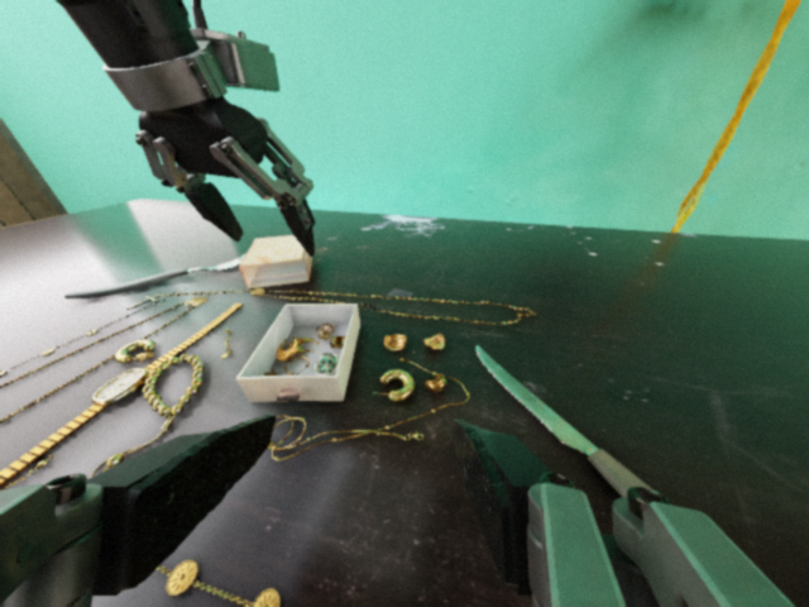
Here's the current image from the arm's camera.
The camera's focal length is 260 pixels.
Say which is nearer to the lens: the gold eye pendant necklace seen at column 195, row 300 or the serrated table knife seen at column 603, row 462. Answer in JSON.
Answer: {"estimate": "serrated table knife"}
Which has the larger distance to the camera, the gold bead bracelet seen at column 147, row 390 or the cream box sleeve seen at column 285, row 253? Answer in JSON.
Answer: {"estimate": "cream box sleeve"}
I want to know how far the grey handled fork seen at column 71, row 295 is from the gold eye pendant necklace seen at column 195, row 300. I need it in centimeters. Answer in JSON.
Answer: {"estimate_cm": 12.8}
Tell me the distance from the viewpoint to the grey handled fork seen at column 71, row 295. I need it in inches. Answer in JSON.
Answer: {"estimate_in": 11.1}
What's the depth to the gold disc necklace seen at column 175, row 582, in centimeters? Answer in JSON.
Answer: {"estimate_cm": 10.9}
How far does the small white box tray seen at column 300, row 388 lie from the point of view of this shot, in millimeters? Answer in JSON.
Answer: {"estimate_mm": 172}
